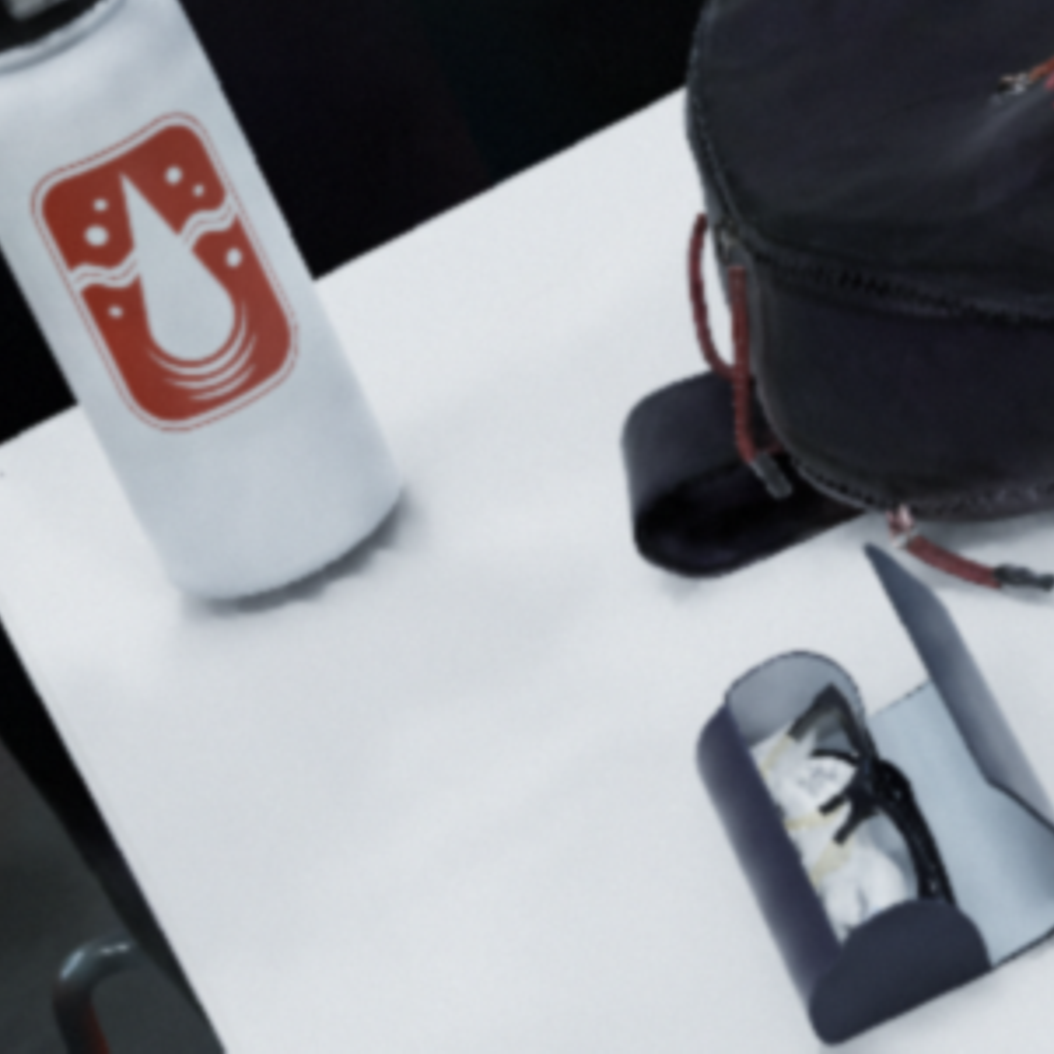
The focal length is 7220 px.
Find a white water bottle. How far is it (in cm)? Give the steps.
Pixel: (159, 316)
Endpoints: (52, 349), (290, 235)
Size in pixels = sqrt((290 - 52)^2 + (349 - 235)^2) = 264 px
Actual size ≈ 9.0 cm
Depth = focal length * actual size / size in pixels = 7220 * 9.0 / 264 = 246.1 cm
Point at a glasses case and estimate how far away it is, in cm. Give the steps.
Pixel: (887, 968)
Endpoints: (738, 861), (1004, 717)
Size in pixels = sqrt((1004 - 738)^2 + (861 - 717)^2) = 302 px
Actual size ≈ 9.6 cm
Depth = focal length * actual size / size in pixels = 7220 * 9.6 / 302 = 229.5 cm
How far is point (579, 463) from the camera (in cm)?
249.3
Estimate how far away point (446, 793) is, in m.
2.339
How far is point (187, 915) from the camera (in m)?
2.336
